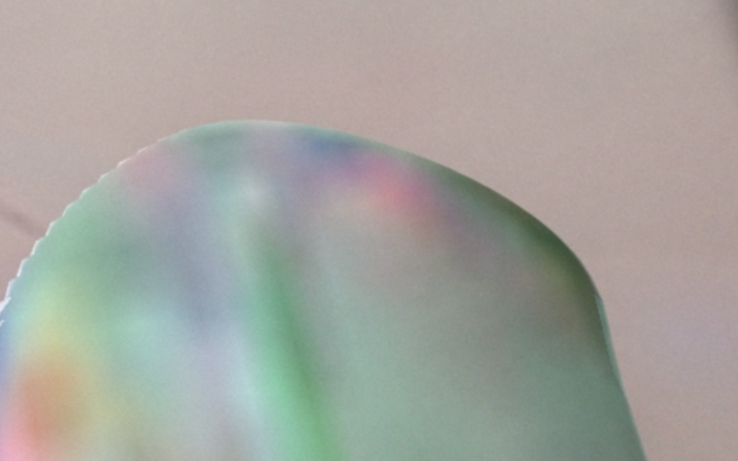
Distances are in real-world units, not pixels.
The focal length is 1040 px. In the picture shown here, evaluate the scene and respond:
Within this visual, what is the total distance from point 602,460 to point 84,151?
0.15m

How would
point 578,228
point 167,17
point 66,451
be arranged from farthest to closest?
point 167,17, point 578,228, point 66,451

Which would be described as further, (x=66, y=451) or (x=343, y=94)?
(x=343, y=94)

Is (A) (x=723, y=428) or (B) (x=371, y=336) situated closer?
(B) (x=371, y=336)

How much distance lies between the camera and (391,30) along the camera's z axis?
251 millimetres

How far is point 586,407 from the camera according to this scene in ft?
0.34

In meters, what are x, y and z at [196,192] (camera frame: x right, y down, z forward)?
(-0.017, -0.004, 0.104)

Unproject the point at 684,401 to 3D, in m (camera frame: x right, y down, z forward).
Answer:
(0.061, 0.033, 0.202)

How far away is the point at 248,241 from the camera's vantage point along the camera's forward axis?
103 millimetres

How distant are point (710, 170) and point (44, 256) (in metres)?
0.18

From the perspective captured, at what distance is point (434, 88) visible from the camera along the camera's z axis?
0.793 ft

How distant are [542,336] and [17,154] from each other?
5.72 inches

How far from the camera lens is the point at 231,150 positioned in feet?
0.35

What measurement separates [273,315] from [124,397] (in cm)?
1.6

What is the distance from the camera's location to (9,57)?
0.23 m

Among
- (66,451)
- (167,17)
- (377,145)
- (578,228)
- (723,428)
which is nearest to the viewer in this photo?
(66,451)

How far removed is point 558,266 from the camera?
10.6 centimetres

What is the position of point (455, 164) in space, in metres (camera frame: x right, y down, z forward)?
(0.019, -0.014, 0.229)

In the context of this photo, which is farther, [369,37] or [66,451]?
[369,37]

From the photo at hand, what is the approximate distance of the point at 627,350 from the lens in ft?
0.68

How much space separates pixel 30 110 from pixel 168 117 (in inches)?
1.16

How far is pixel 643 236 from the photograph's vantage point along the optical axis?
0.22 metres

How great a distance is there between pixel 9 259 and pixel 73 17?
2.72 inches
